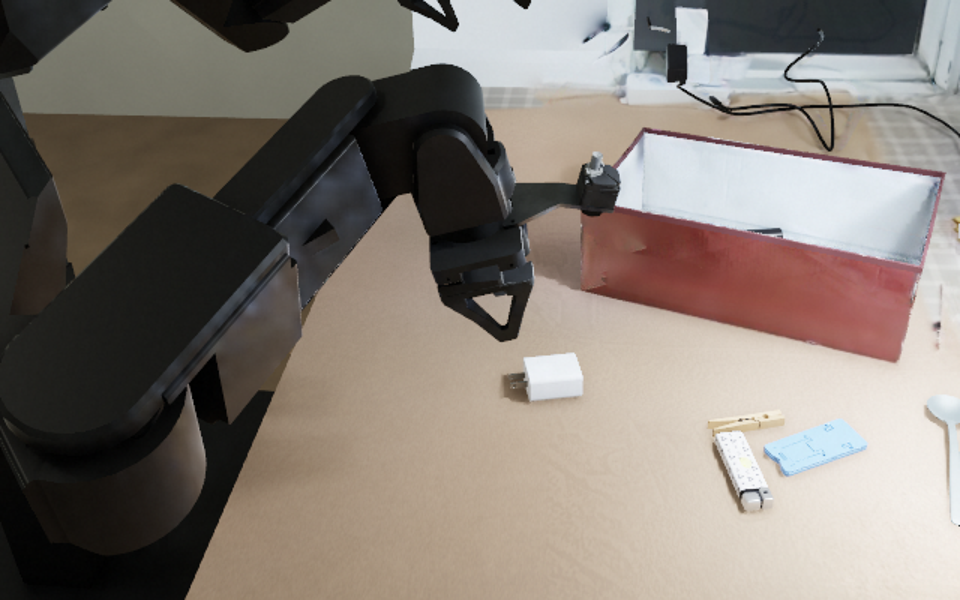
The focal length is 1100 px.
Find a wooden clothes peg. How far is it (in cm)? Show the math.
Pixel: (764, 419)
Edges: (711, 428), (784, 416)
Size in pixels = sqrt((784 - 711)^2 + (428 - 416)^2) = 74 px
True size ≈ 6.2 cm
Distance = focal length * true size / size in pixels = 1100 * 6.2 / 74 = 92.2 cm
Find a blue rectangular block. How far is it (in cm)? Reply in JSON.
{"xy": [819, 447], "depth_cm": 89.5}
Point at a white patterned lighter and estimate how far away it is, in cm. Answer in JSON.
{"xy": [738, 470], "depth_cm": 86.8}
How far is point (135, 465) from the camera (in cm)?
53.3
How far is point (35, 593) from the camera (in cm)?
125.0
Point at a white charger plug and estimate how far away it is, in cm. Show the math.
Pixel: (552, 371)
Edges: (523, 380), (581, 373)
Size in pixels = sqrt((581 - 523)^2 + (380 - 373)^2) = 58 px
True size ≈ 5.2 cm
Distance = focal length * true size / size in pixels = 1100 * 5.2 / 58 = 98.6 cm
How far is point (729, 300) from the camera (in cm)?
103.5
